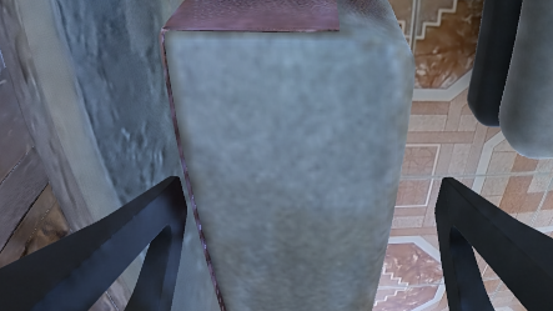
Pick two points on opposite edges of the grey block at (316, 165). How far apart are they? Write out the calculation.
Actual size ≈ 4.6 cm
Opposite edges: (187, 187), (404, 151)
Size in the image = √((404 − 187)² + (187 − 151)²) = 220 px
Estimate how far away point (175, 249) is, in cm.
10.6
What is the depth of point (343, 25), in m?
0.068
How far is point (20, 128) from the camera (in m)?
0.242
